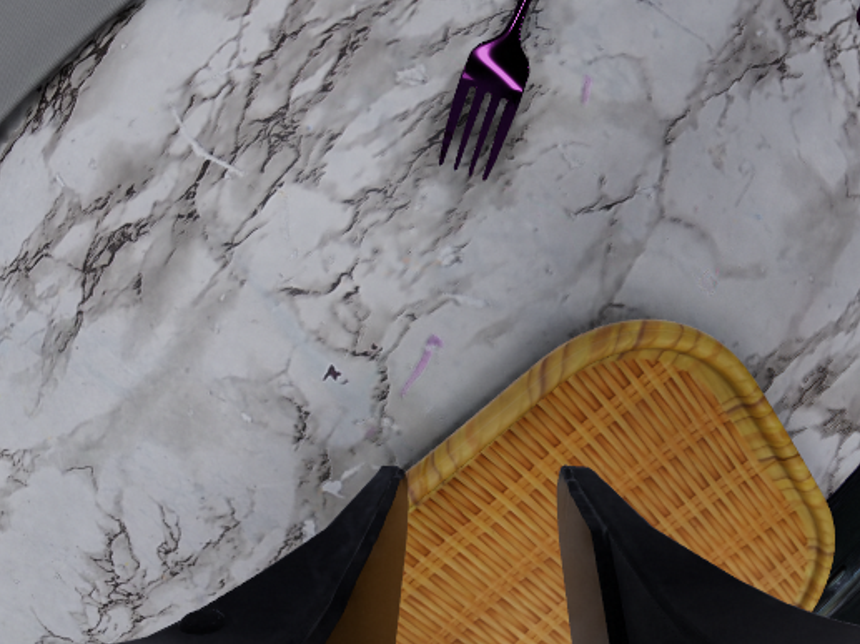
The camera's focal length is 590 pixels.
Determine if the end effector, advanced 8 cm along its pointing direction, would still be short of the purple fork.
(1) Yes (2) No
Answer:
(1)
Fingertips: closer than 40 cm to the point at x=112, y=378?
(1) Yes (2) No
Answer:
(1)
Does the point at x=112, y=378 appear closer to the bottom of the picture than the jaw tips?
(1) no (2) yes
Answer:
(1)
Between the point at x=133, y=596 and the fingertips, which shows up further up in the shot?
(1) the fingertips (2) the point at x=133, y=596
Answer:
(1)
